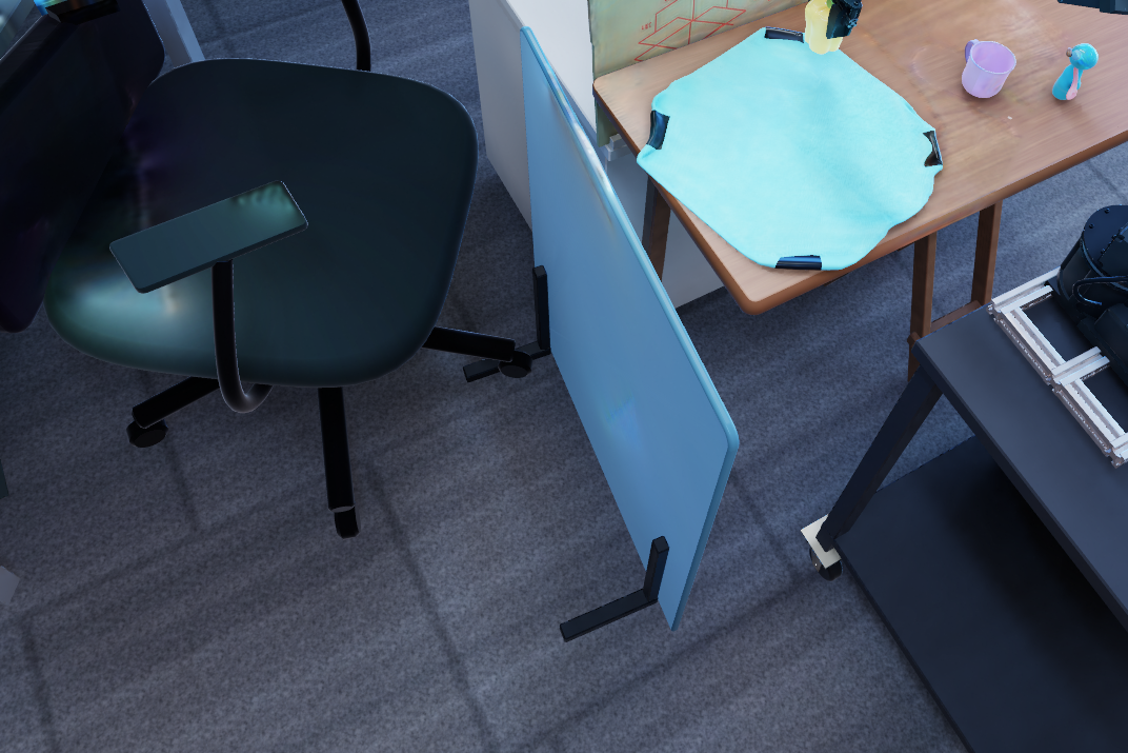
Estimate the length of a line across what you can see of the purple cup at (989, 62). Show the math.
Actual size ≈ 6.5 cm
Opposite edges: (985, 97), (992, 41)
Size in the image = √((992 - 985)² + (97 - 41)²) = 56 px
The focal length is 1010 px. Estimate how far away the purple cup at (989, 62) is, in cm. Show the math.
Depth = focal length · actual size / size in the image = 1010 · 6.5 / 56 = 117.2 cm
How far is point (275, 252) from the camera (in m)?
1.27
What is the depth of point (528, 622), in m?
1.48
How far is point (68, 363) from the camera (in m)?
1.64
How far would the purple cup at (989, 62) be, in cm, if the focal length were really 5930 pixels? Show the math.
Depth = focal length · actual size / size in the image = 5930 · 6.5 / 56 = 688.3 cm
